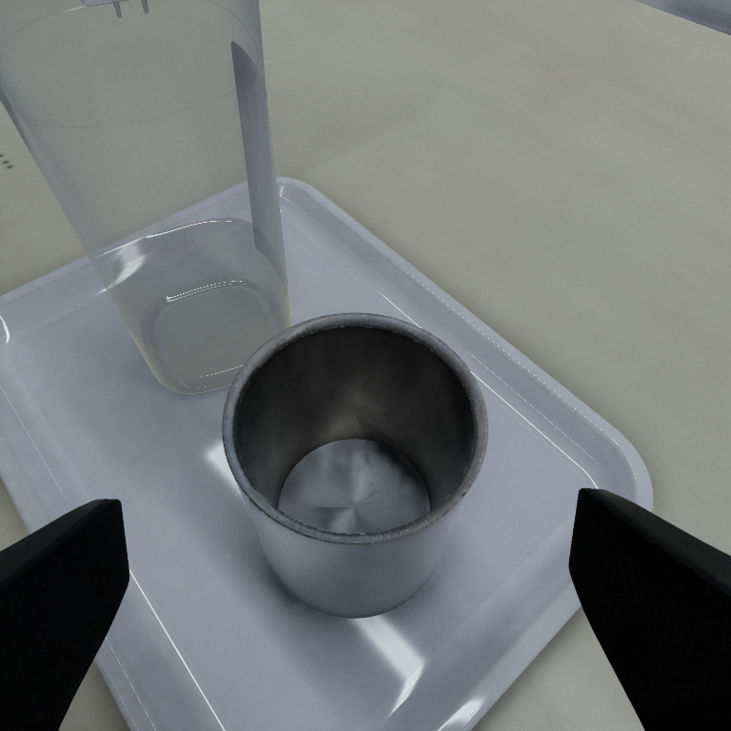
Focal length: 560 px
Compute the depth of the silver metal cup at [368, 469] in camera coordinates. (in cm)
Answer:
20.9
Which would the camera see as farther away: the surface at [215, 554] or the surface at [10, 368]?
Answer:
surface at [10, 368]
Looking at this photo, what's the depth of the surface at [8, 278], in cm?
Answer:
28.4
